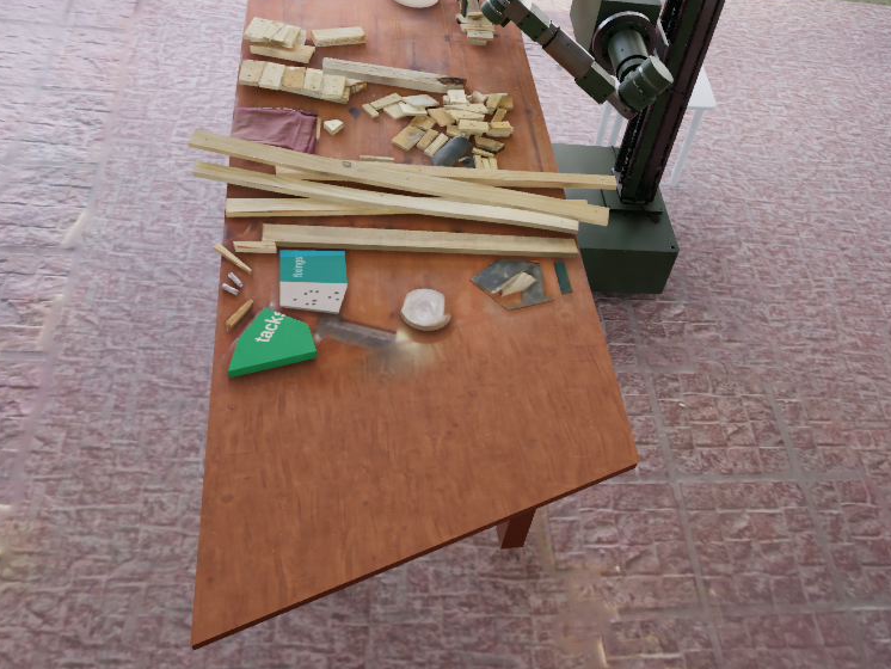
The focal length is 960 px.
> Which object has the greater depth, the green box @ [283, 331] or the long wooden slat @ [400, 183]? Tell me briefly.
The long wooden slat is further away.
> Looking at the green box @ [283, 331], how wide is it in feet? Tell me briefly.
0.4 ft or so.
